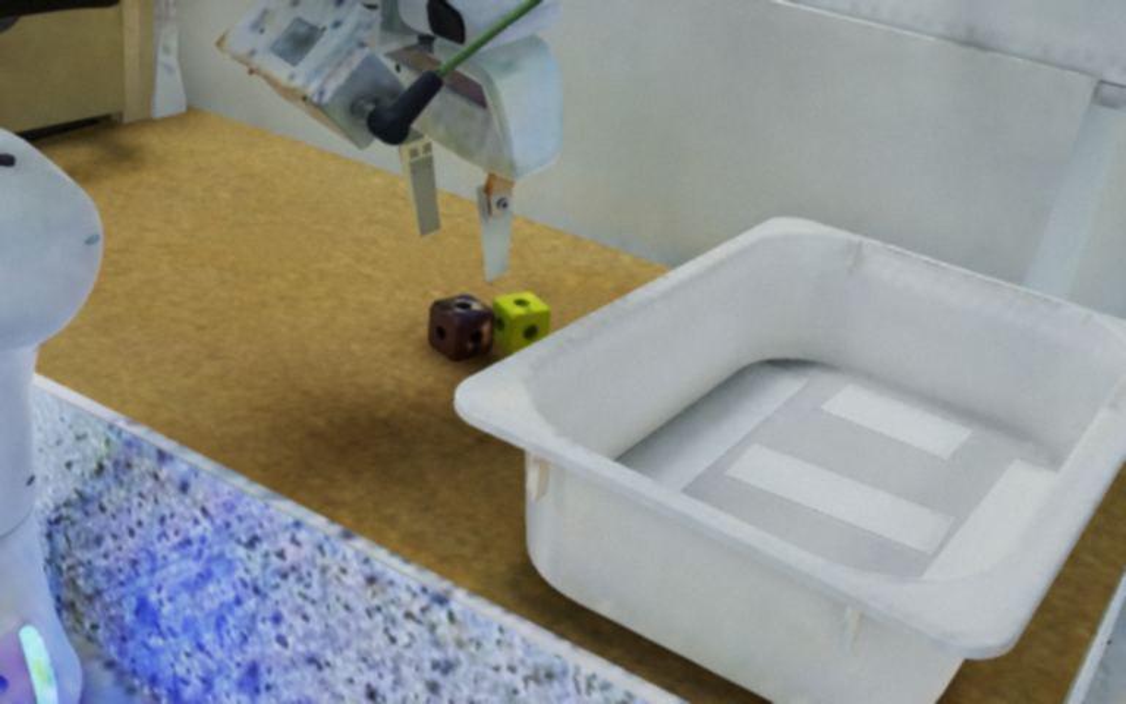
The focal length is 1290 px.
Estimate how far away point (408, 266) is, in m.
1.053
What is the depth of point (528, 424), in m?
0.637
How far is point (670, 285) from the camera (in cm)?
81.6
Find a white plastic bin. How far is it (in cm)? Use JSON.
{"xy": [920, 464], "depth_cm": 84.8}
